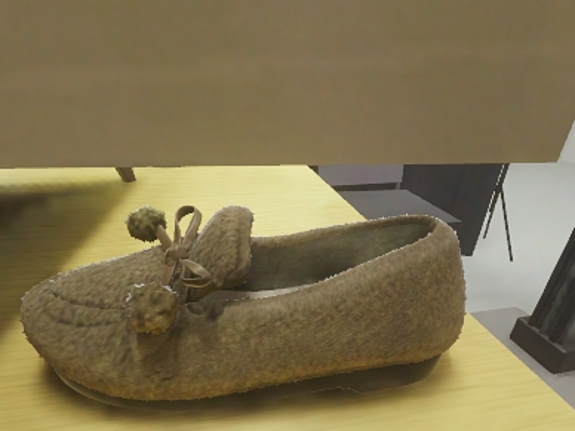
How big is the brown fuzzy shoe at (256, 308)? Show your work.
Actual size ≈ 22.7 cm
Edges: (21, 308), (465, 308)
Size in the image = 465 − 21 = 444 px
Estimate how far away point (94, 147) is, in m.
0.07
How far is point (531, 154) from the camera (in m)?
0.09
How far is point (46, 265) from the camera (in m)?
0.29
